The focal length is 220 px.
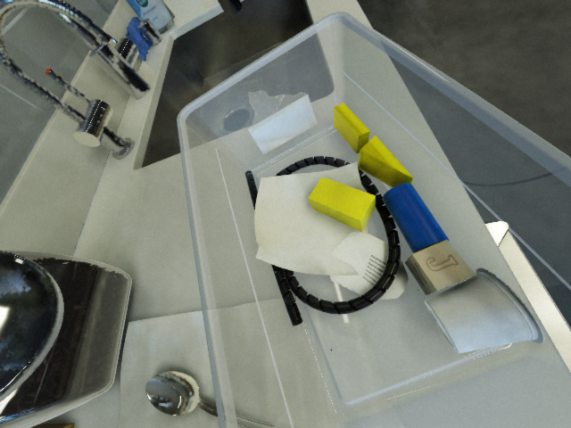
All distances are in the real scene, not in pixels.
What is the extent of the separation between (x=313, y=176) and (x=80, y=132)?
1.429 ft

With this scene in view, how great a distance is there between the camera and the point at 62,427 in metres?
0.246

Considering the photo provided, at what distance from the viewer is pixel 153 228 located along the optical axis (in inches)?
13.73

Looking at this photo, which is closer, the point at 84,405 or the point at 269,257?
the point at 269,257

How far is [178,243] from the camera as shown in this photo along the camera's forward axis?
317 mm

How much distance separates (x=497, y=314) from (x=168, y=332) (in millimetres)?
305

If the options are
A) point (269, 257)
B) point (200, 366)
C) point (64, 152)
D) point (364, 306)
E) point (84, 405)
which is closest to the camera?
point (364, 306)

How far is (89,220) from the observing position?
419 mm

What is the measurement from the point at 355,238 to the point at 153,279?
274 millimetres

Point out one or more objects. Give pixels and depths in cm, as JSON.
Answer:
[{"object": "white sheet", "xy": [314, 232], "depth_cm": 24.2}, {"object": "faucet", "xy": [74, 15], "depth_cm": 33.1}, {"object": "flat yellow block", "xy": [343, 114], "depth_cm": 26.2}, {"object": "paper slip", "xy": [362, 253], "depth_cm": 21.6}, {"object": "white coffee pod cup", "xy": [475, 302], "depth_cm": 14.4}]

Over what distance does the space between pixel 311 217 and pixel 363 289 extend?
92mm

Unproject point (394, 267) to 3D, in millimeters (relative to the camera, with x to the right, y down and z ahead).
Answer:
(96, 47, 194)

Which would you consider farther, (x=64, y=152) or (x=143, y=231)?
(x=64, y=152)

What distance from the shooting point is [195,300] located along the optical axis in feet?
0.883

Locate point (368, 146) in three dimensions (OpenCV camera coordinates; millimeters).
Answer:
(87, -71, 231)

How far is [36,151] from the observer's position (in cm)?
37.9

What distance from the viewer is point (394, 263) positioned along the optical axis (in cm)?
19.5

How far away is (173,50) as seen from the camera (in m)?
0.684
